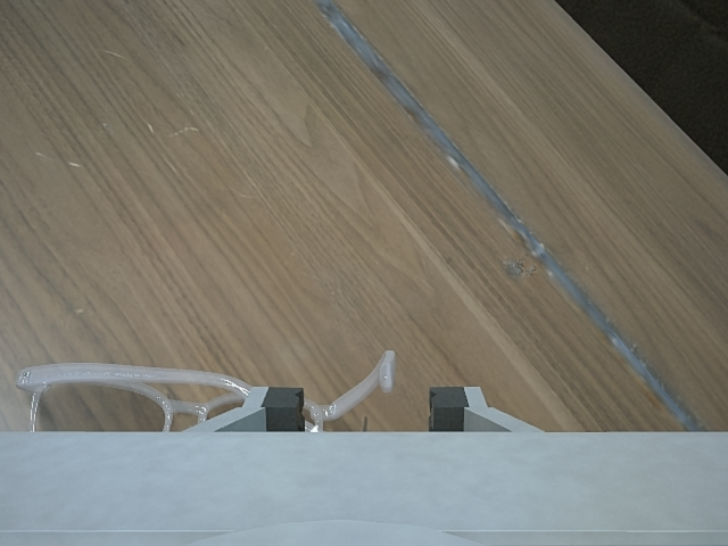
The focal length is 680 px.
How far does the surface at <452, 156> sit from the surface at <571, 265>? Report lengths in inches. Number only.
4.6
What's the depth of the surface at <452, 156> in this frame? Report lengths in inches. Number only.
19.5
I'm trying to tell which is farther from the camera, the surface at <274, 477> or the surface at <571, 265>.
surface at <571, 265>
